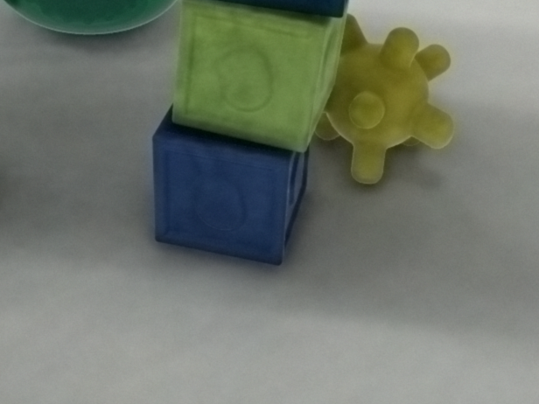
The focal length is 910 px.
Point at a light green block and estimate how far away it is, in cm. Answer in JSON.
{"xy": [249, 74], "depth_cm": 33.1}
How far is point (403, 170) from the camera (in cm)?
42.7
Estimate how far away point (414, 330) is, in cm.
34.3
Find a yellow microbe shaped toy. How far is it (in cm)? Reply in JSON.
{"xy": [381, 84], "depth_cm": 39.7}
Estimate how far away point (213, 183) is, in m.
0.351
